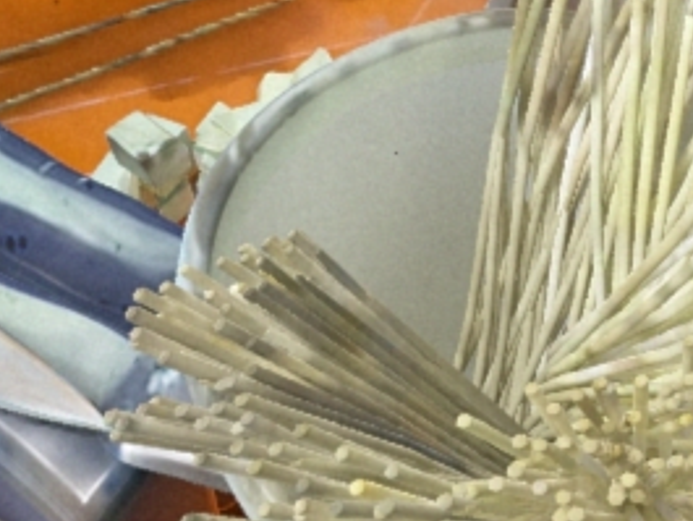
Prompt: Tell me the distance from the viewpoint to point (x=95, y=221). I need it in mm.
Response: approximately 348 mm

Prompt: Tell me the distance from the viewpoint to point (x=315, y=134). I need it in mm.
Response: approximately 305 mm

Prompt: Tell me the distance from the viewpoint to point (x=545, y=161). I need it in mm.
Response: approximately 305 mm

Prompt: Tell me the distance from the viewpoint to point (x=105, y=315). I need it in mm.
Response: approximately 331 mm

